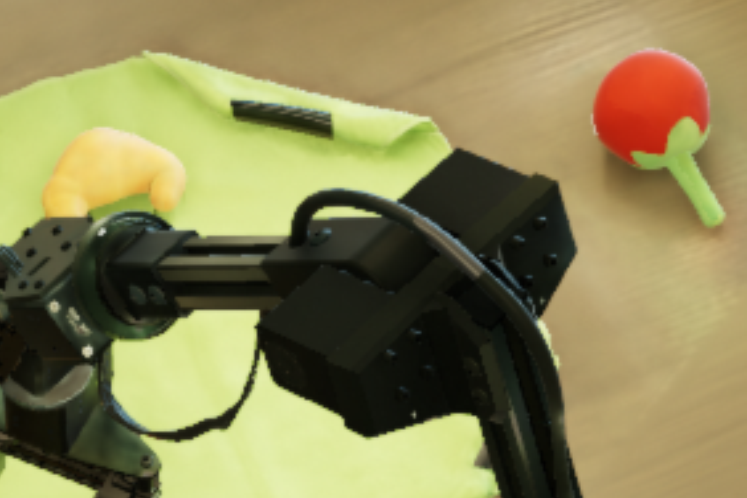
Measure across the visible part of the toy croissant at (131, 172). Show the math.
True size ≈ 5.9 cm
Opposite edges: (52, 172), (184, 172)
Size in the image = 184 − 52 = 132 px
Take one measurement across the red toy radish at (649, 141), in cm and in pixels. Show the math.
True size ≈ 4.4 cm
Opposite edges: (607, 147), (707, 135)
Size in the image = √((707 − 607)² + (147 − 135)²) = 101 px
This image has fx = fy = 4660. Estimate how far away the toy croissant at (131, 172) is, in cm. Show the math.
Distance = focal length × true size ÷ size in the image = 4660 × 5.9 ÷ 132 = 208.3 cm
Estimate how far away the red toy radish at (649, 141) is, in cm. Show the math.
Distance = focal length × true size ÷ size in the image = 4660 × 4.4 ÷ 101 = 203.0 cm
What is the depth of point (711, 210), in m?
2.074
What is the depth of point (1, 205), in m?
2.099
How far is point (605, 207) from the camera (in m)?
2.089
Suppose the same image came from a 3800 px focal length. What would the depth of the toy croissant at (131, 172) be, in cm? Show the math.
Distance = focal length × true size ÷ size in the image = 3800 × 5.9 ÷ 132 = 169.8 cm
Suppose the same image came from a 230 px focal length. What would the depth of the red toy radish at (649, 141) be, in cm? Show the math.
Distance = focal length × true size ÷ size in the image = 230 × 4.4 ÷ 101 = 10.0 cm
